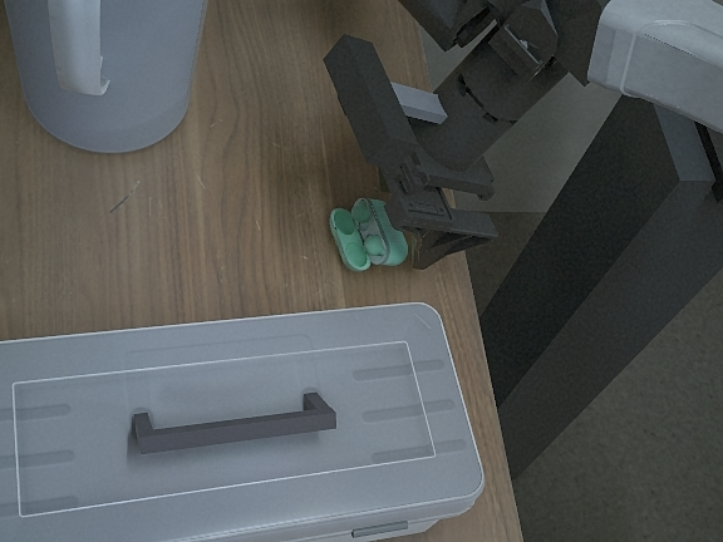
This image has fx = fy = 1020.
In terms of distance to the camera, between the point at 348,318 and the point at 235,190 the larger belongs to the point at 235,190.
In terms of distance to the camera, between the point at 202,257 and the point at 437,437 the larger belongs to the point at 202,257.
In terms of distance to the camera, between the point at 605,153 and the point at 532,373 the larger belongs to the point at 532,373.
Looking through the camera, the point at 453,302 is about 822mm away.
